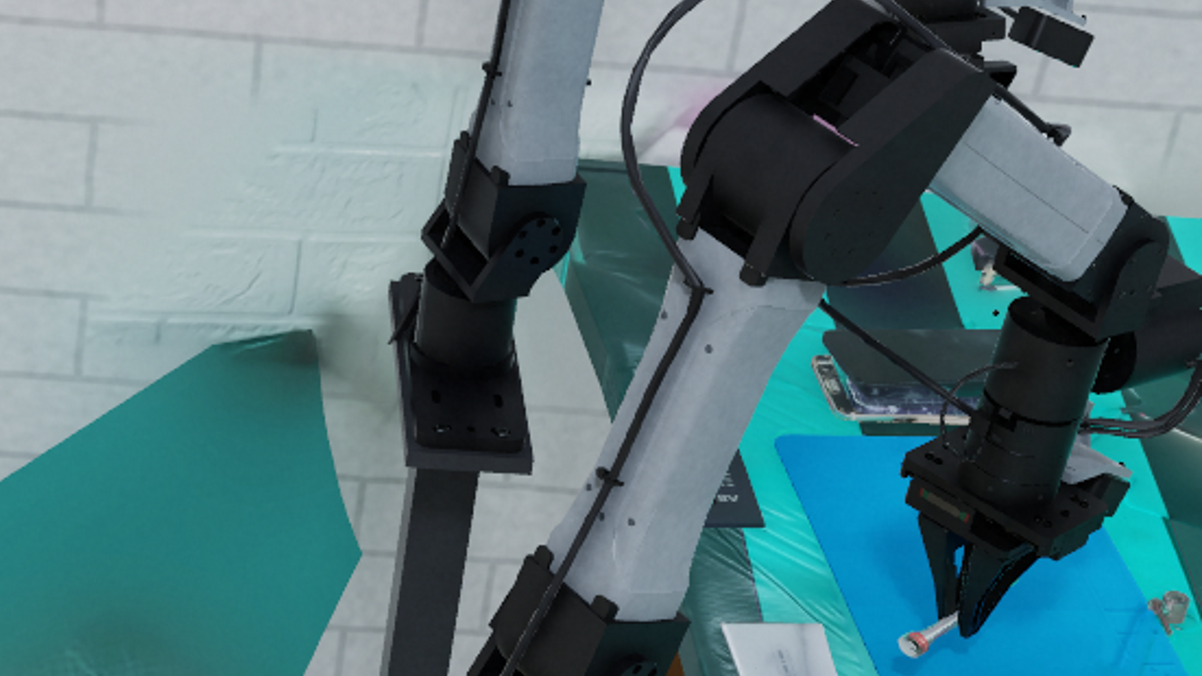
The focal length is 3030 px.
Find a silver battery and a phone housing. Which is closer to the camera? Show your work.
Silver battery: pixel (790, 648), depth ≈ 177.3 cm
Phone housing: pixel (827, 382), depth ≈ 201.8 cm
Compare the depths: 177.3 < 201.8
Closer: silver battery
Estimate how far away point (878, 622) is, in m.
1.806
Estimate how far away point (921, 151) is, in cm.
141.7
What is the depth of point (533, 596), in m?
1.534
